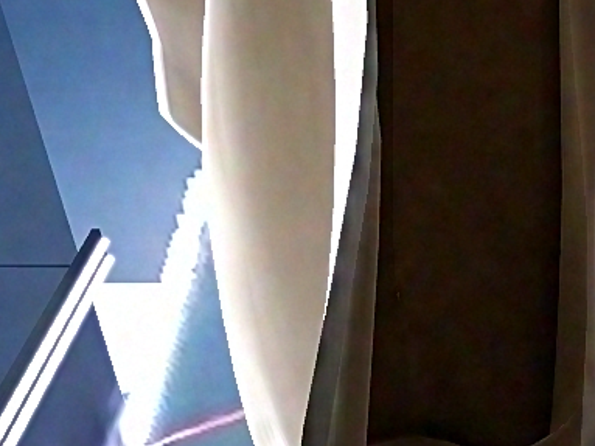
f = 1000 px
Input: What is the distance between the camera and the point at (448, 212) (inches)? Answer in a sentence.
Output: I'd say 13.4 inches.
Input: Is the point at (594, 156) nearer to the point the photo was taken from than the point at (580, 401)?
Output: Yes
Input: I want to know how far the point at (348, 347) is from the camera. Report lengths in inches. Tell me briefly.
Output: 6.6 inches from the camera.
